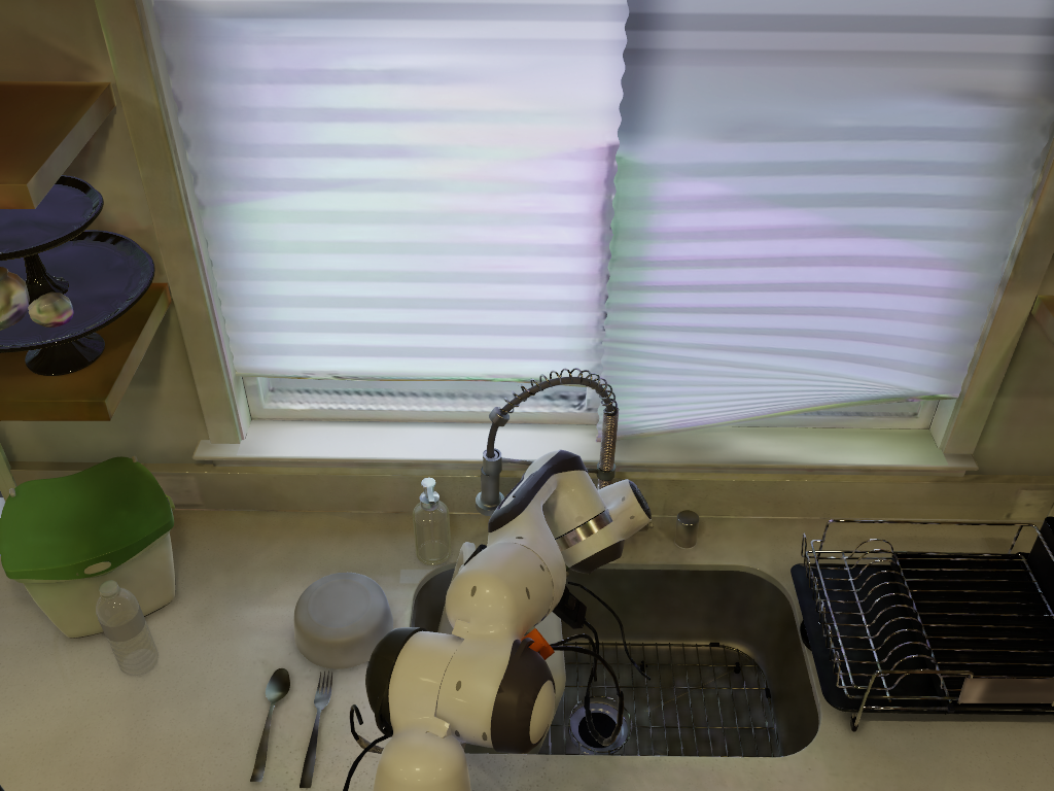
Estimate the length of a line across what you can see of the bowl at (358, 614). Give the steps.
Real size ≈ 16.9 cm
Edge pixels: (294, 621), (392, 621)
Apparent size = 392 − 294 = 98 px
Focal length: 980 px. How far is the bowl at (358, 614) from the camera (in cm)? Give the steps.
Depth = focal length × real size ÷ apparent size = 980 × 16.9 ÷ 98 = 169.0 cm
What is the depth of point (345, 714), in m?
1.625
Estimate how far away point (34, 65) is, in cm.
143.3
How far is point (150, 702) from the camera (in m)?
1.638
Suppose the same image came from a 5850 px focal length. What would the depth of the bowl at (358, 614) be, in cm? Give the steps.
Depth = focal length × real size ÷ apparent size = 5850 × 16.9 ÷ 98 = 1008.8 cm
